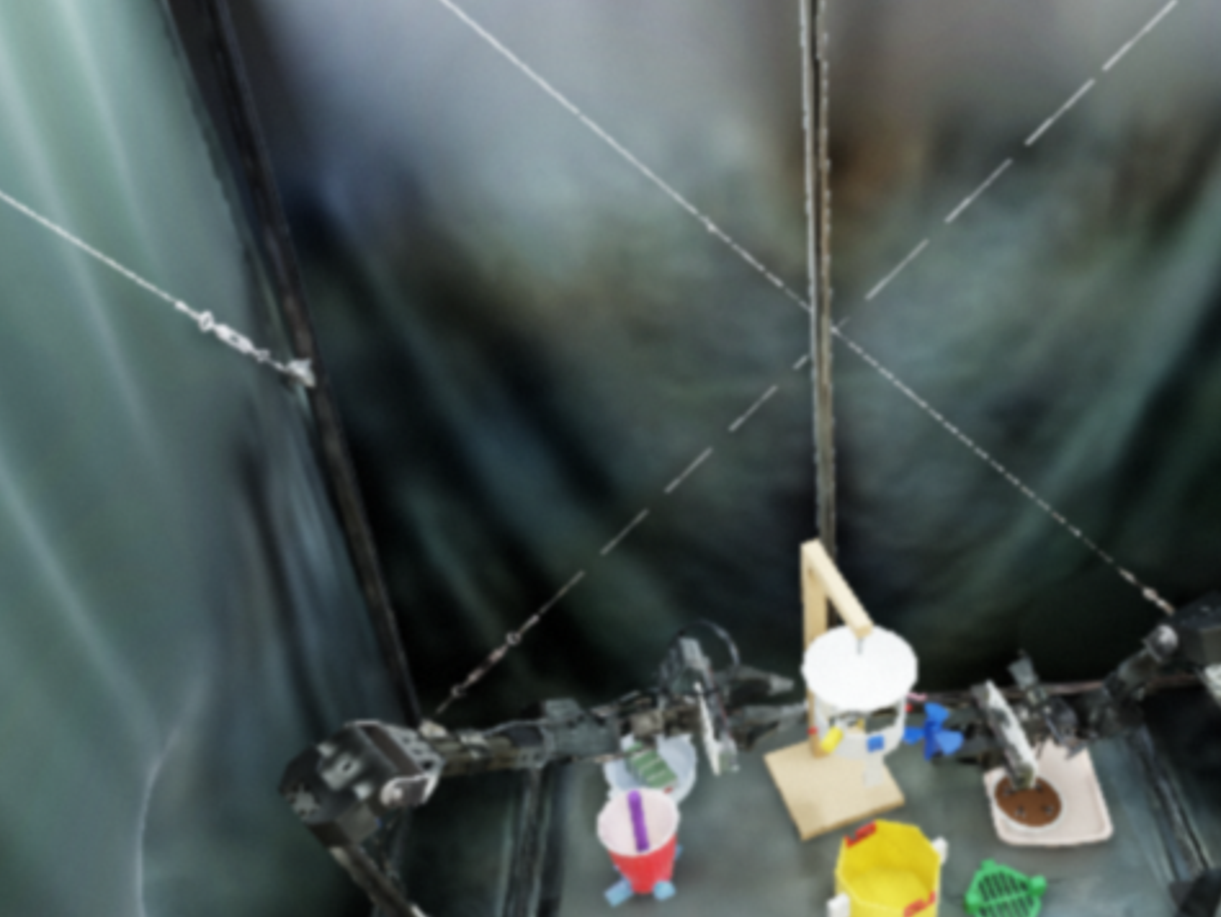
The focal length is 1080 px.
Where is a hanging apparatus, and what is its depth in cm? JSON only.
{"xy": [851, 776], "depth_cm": 150.4}
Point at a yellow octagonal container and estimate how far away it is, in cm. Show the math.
Position in the image: (879, 882)
Opposite edges: (835, 876), (937, 898)
Size in pixels = sqrt((937 - 835)**2 + (898 - 876)**2) = 104 px
Physical size ~ 12.1 cm
Depth = focal length * physical size / size in pixels = 1080 * 12.1 / 104 = 125.7 cm
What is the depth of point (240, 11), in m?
1.054
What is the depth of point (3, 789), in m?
0.721
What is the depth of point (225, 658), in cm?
106.9
